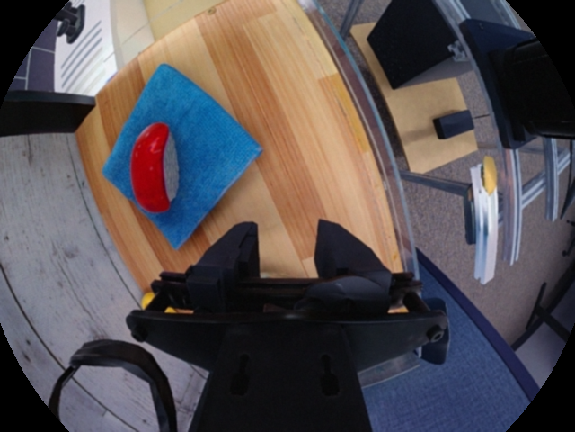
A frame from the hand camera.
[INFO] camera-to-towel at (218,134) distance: 11.8 cm
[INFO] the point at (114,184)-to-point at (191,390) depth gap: 2.9 cm
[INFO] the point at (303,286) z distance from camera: 7.0 cm
